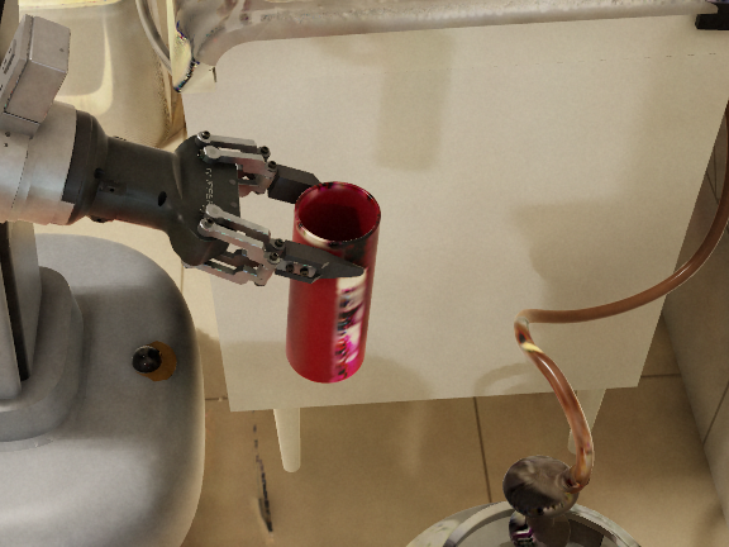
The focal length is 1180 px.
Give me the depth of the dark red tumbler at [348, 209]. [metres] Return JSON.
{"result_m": 0.79}
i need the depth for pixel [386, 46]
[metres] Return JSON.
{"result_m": 1.13}
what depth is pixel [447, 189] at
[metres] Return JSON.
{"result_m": 1.29}
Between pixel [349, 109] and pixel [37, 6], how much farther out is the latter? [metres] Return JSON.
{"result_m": 0.74}
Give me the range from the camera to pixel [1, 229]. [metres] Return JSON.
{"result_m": 1.25}
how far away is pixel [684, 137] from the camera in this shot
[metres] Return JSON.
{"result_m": 1.26}
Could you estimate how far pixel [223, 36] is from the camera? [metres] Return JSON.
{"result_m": 1.09}
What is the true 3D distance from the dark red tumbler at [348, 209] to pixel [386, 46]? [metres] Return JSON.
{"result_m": 0.38}
